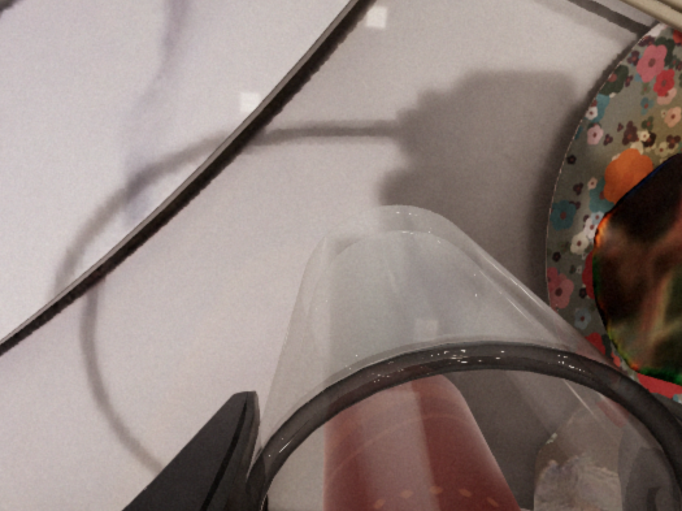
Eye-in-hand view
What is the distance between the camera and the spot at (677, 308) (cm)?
23.3 cm
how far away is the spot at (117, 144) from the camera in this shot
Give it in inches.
8.0 in
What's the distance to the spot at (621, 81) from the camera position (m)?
0.211 m
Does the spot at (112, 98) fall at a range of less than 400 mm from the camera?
Yep
